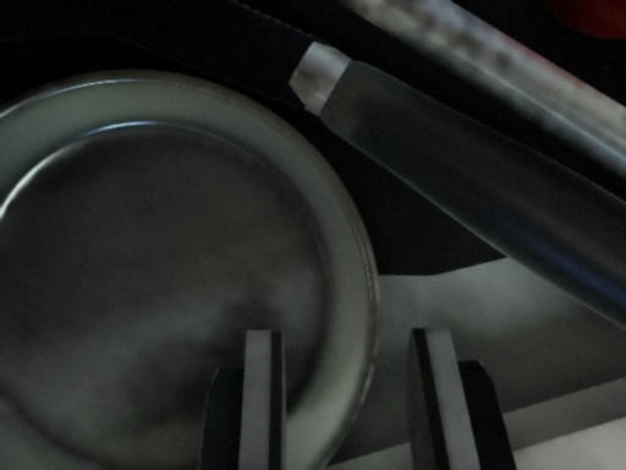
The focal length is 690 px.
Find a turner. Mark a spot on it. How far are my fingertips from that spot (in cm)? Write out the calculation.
Where the fingertips would meet: pixel (349, 352), depth ~ 13.6 cm
Turner: pixel (426, 29), depth ~ 12.7 cm
Ahead = object depth - fingertip depth = 12.7 - 13.6 = -0.9 cm
Right of the fingertips ~ 1.4 cm
Down from the fingertips ~ -6.0 cm
Total distance = sqrt(ahead**2 + right**2 + down**2) = sqrt((-0.9)**2 + 1.4**2 + (-6.0)**2) = 6.2 cm
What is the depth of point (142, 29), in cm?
13.5
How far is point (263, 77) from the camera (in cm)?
13.4
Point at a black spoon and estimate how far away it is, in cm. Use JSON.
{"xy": [499, 180], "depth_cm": 13.0}
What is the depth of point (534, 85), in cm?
12.4
